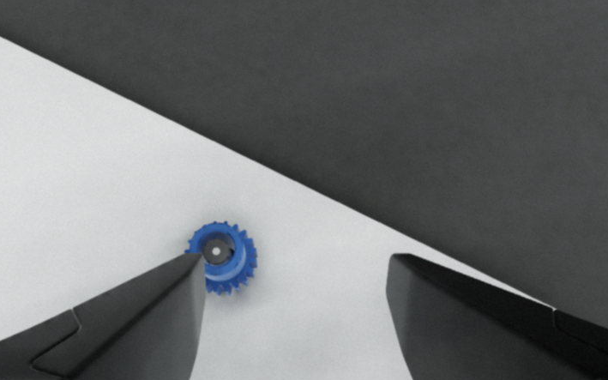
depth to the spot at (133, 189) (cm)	13.9
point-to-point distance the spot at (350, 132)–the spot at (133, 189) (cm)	8.2
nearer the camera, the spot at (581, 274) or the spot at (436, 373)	spot at (436, 373)
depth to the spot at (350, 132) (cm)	16.1
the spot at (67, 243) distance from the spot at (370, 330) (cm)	10.4
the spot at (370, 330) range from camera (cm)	12.9
